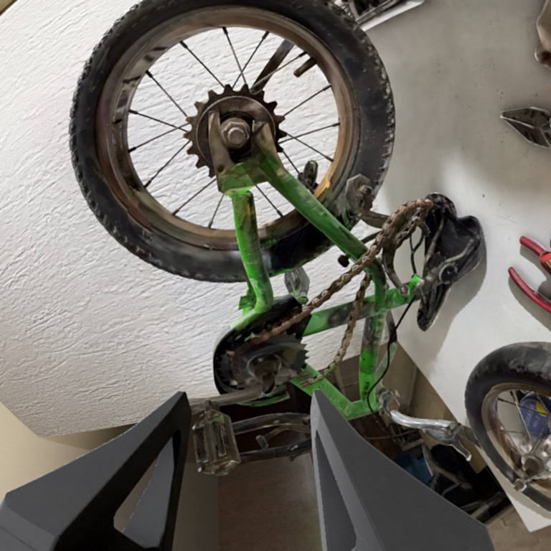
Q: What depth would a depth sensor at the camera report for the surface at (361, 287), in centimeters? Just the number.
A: 32.0
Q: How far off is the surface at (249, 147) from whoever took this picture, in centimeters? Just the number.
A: 19.3
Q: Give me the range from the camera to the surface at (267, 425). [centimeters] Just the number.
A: 50.8
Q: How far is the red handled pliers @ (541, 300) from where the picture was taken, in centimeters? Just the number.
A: 19.9
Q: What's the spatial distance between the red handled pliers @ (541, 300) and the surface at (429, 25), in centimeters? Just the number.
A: 33.1
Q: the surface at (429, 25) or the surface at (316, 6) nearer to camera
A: surface at (316, 6)
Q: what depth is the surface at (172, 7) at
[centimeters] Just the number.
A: 13.5
